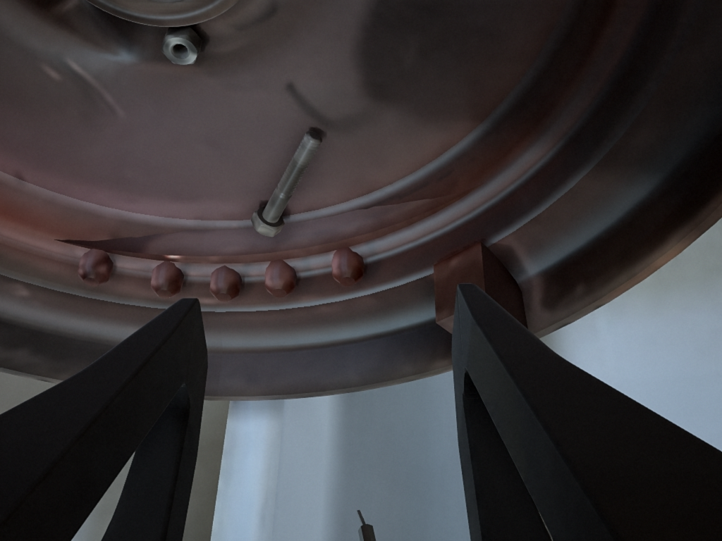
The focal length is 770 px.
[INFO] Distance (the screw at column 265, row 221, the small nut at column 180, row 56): 0.049 m.
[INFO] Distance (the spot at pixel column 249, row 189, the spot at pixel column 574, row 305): 0.085 m.
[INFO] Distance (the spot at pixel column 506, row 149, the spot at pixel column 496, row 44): 0.024 m.
